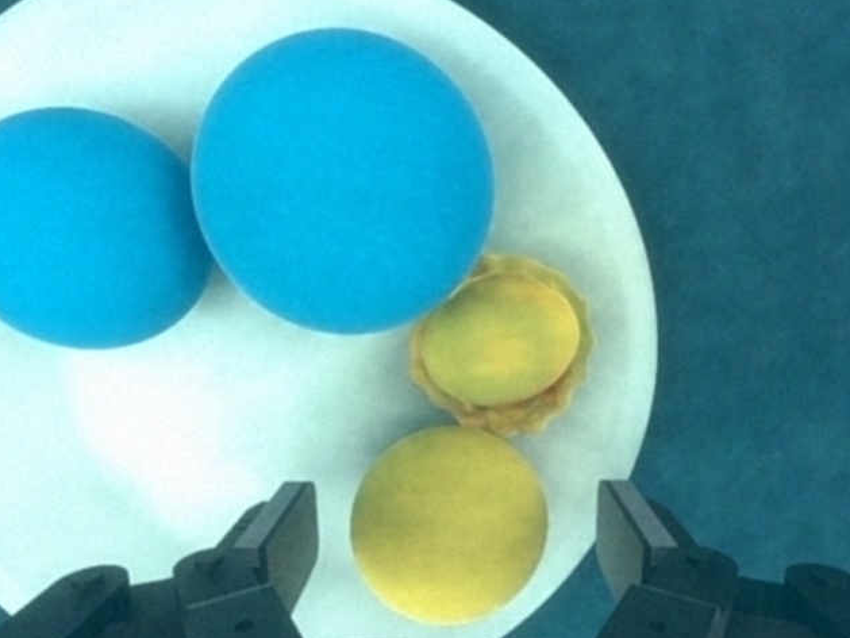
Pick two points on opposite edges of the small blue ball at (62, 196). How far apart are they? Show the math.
Actual size ≈ 4.7 cm
Opposite edges: (38, 108), (105, 350)
Size in pixels = √((105 − 38)² + (350 − 108)²) = 251 px
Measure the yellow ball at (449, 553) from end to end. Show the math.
Actual size ≈ 4.6 cm
Opposite edges: (449, 426), (449, 624)
Size in pixels = 624 − 426 = 198 px
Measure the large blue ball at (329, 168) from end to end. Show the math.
Actual size ≈ 5.6 cm
Opposite edges: (232, 71), (453, 291)
Size in pixels = √((453 − 232)² + (291 − 71)²) = 312 px
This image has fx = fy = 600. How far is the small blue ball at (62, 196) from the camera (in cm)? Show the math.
Distance = focal length × actual size ÷ size in pixels = 600 × 4.7 ÷ 251 = 11.2 cm
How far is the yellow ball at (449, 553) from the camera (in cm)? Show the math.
Distance = focal length × actual size ÷ size in pixels = 600 × 4.6 ÷ 198 = 13.9 cm
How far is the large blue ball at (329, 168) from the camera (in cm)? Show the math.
Distance = focal length × actual size ÷ size in pixels = 600 × 5.6 ÷ 312 = 10.8 cm
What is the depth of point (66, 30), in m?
0.131
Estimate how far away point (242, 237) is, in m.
0.107
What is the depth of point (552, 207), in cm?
15.5
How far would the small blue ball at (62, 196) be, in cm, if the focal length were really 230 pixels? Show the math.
Distance = focal length × actual size ÷ size in pixels = 230 × 4.7 ÷ 251 = 4.3 cm
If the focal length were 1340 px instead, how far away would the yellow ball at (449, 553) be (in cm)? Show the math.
Distance = focal length × actual size ÷ size in pixels = 1340 × 4.6 ÷ 198 = 31.1 cm
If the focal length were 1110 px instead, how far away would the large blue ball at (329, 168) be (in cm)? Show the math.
Distance = focal length × actual size ÷ size in pixels = 1110 × 5.6 ÷ 312 = 19.9 cm
